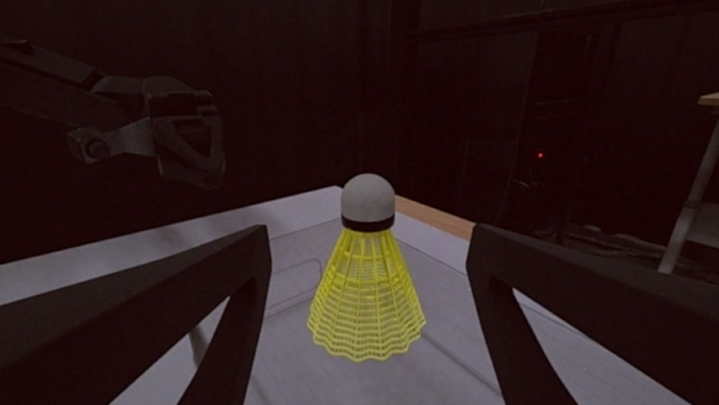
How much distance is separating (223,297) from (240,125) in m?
1.41

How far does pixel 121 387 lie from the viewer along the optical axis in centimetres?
3.3

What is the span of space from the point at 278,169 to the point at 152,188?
0.49 m

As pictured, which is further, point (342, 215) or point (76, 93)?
point (76, 93)

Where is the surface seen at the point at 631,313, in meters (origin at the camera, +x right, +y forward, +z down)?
(0.033, 0.039, 0.013)

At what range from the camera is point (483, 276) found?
0.08m

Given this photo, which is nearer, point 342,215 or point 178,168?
point 342,215

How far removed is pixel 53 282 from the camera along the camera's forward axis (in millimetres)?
328

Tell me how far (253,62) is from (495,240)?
55.04 inches

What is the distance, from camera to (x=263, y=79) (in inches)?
52.19

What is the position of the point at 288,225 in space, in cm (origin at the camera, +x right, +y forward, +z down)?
(-10.1, 45.9, 3.4)

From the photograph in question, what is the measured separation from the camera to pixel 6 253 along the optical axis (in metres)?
1.02

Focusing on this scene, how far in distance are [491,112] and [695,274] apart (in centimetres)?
111.3

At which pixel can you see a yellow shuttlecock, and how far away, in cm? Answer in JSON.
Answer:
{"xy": [360, 197], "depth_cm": 13.8}

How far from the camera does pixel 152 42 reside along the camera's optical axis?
1094 millimetres

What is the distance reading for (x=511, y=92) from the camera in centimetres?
140.6

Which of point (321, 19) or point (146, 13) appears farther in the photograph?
point (321, 19)

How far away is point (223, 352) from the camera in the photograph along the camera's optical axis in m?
0.07
